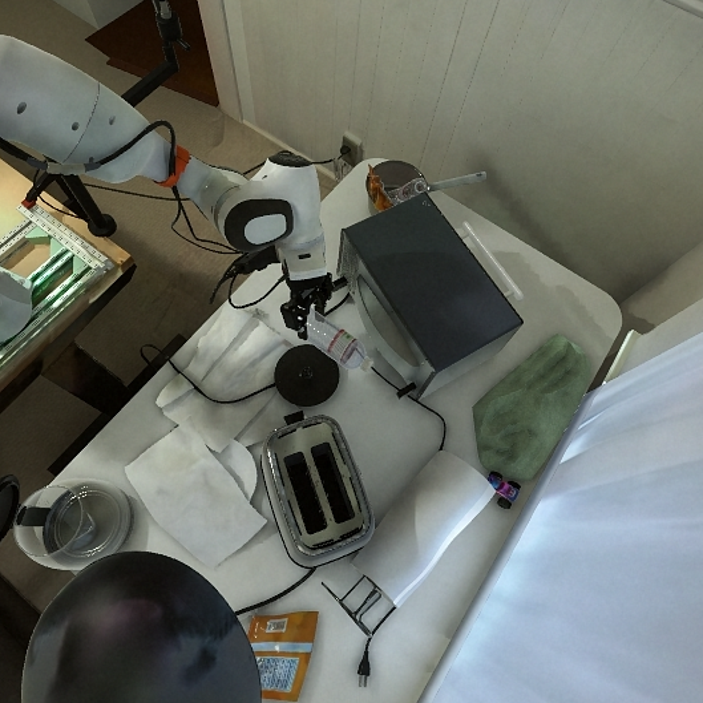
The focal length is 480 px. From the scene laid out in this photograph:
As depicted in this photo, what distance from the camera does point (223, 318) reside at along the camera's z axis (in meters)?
1.063

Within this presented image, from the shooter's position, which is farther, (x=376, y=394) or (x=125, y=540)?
(x=376, y=394)

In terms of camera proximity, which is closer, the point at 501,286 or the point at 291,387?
the point at 291,387

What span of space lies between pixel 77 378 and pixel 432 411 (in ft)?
3.109

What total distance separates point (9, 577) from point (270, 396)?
1207 millimetres

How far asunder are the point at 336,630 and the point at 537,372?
0.668m

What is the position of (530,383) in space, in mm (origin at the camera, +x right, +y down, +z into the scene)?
(397, 70, 1065)

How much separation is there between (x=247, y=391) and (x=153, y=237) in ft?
4.231

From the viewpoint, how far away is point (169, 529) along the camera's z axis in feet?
3.016

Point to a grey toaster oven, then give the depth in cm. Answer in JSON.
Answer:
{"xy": [394, 253], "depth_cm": 96.6}

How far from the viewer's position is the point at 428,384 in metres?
0.945

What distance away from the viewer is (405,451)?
40.55 inches

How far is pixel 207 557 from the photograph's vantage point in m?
0.924

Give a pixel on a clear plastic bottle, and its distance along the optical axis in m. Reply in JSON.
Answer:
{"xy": [346, 348], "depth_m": 0.931}

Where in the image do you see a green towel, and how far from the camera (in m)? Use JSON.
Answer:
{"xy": [512, 444], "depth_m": 1.040}

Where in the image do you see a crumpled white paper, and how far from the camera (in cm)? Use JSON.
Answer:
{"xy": [243, 348], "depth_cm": 106.2}

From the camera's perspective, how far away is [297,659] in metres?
0.851

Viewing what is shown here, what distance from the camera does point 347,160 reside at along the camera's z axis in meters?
2.022

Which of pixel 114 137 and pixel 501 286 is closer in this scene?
pixel 114 137

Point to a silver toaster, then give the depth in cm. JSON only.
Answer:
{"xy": [299, 493], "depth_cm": 91.9}

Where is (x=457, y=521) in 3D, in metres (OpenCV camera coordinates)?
(0.193, 0.308, 0.879)

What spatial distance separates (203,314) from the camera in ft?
6.279
